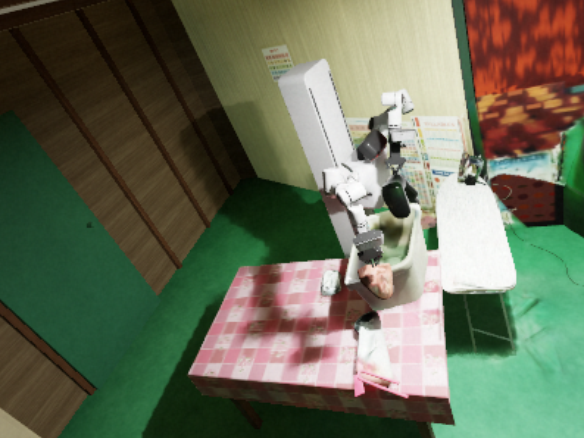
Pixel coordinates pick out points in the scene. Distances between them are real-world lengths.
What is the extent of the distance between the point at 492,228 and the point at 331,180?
983 mm

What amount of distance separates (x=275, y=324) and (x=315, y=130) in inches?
38.27

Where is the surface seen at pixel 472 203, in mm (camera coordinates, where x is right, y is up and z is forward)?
(1008, 111, 1991)

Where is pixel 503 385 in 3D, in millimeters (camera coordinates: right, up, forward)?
(1085, -809, 1958)

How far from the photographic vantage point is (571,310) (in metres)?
2.090

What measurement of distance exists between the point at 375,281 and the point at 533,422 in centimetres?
110.8

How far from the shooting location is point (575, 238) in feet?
7.873

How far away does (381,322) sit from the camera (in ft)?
5.403

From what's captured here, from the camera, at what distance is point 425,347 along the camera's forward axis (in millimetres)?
1484

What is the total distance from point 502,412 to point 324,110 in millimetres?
1677

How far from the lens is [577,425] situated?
1.737m

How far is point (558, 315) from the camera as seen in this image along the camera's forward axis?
210.0 cm

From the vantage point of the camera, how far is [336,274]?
75.38 inches

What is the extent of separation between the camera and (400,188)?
5.004 ft

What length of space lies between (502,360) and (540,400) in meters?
0.230

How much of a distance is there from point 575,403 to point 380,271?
120.9 centimetres

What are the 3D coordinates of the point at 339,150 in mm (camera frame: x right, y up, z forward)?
(250, 365, 1796)

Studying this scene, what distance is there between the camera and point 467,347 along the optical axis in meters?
2.164
